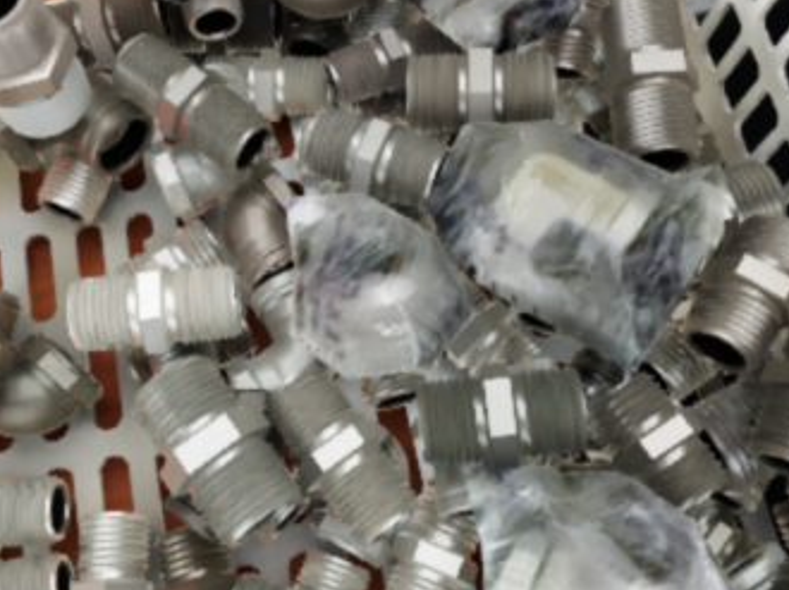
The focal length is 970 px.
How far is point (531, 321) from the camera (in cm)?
26.6
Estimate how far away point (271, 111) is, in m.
0.312
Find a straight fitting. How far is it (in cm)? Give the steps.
Location: (197, 397)
Endpoints: (160, 372), (267, 523)
Apparent size = √((267 - 160)² + (523 - 372)²) = 185 px
Physical size ≈ 4.5 cm
Distance from the camera = focal length · physical size / apparent size = 970 · 4.5 / 185 = 23.6 cm
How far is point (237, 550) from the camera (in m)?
0.279
